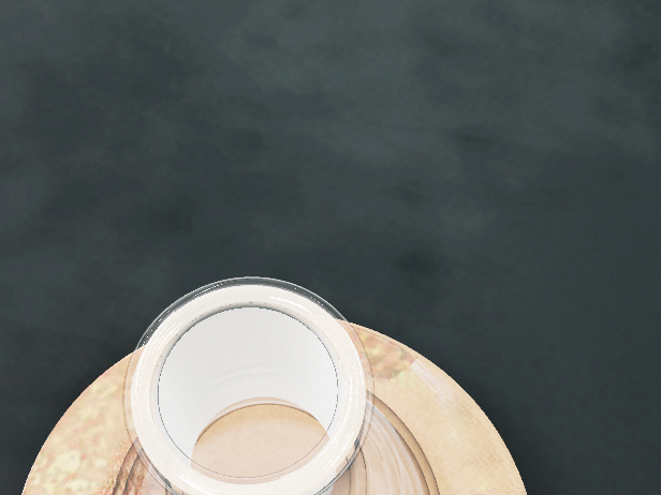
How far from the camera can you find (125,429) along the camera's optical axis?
7.19 inches

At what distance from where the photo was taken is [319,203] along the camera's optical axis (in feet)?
0.818

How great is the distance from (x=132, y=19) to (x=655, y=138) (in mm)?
124

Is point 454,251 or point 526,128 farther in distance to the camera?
point 526,128

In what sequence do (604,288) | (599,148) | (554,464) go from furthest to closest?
(599,148) > (604,288) > (554,464)

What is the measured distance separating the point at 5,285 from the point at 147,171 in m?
0.040

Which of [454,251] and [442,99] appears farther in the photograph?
[442,99]

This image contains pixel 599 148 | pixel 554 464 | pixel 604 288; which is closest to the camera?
pixel 554 464

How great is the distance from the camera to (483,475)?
18.3 cm

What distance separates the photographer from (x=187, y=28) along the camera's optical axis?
277 millimetres

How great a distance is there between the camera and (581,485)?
0.216m

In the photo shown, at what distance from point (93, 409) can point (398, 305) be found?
74mm

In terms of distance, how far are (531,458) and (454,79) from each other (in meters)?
0.095

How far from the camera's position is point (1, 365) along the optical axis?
0.726 feet

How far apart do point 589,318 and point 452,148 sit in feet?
0.163

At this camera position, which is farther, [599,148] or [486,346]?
[599,148]

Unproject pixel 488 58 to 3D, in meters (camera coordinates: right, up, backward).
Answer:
(0.037, 0.045, -0.277)

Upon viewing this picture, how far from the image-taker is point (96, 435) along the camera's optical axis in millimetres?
181

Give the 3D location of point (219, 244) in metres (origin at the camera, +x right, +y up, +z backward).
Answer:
(-0.023, 0.001, -0.241)

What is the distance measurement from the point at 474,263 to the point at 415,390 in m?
0.059

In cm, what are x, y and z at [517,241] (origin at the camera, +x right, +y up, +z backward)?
(3.9, 0.1, -24.7)

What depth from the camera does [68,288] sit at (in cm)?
23.2

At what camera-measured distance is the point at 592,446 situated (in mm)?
221
